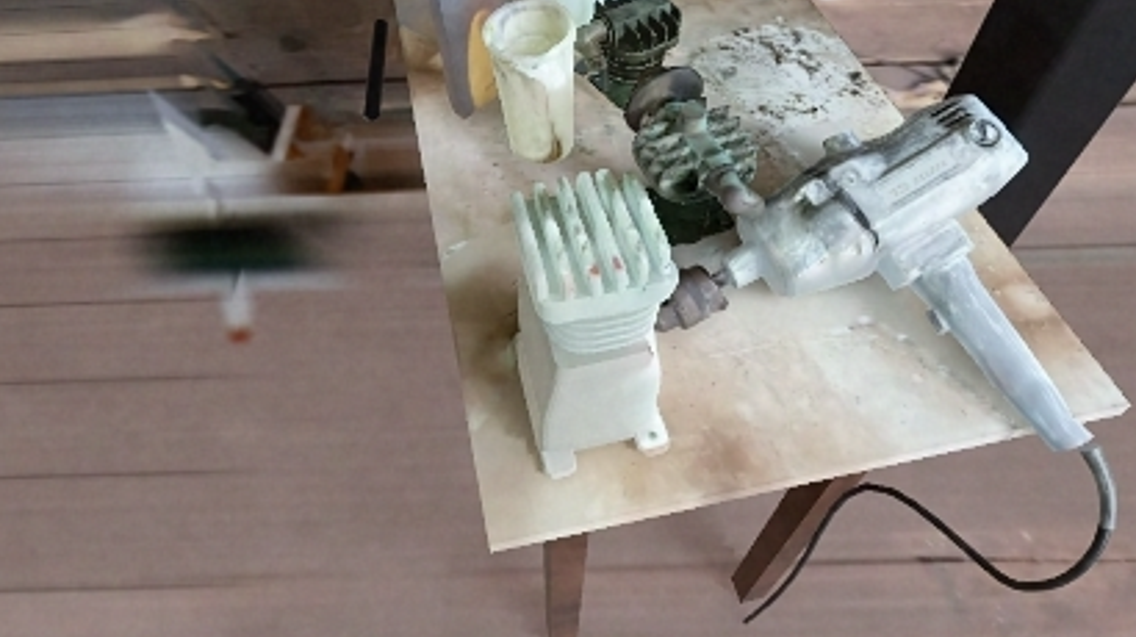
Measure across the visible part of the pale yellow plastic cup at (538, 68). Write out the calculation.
True size ~ 18.5 cm
Endpoints: (521, 0), (561, 160)
Size in the image = sqrt((561 - 521)**2 + (160 - 0)**2) = 165 px
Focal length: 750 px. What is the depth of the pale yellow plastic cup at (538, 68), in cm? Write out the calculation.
Depth = focal length * true size / size in the image = 750 * 18.5 / 165 = 84.1 cm
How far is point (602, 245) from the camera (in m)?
0.494
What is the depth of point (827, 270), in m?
0.668
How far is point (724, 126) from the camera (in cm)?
72.7
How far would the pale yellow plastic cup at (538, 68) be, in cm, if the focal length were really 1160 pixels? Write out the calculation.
Depth = focal length * true size / size in the image = 1160 * 18.5 / 165 = 130.1 cm
